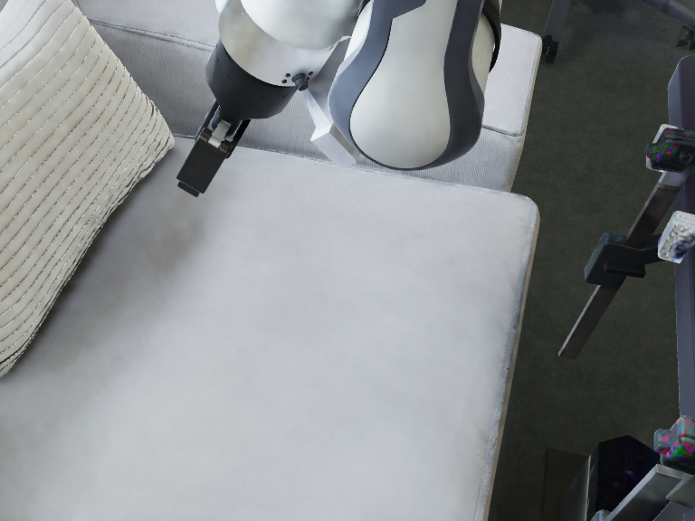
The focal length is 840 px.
Input: Of the point at [68, 32] and the point at [372, 46], which is a longer way from the camera?
Output: The point at [68, 32]
Input: For this photo, is the point at [690, 452] or the point at [317, 97] closer to the camera?
Output: The point at [690, 452]
Input: Is the point at [177, 26] or the point at [294, 75] the nearer one?
Output: The point at [294, 75]
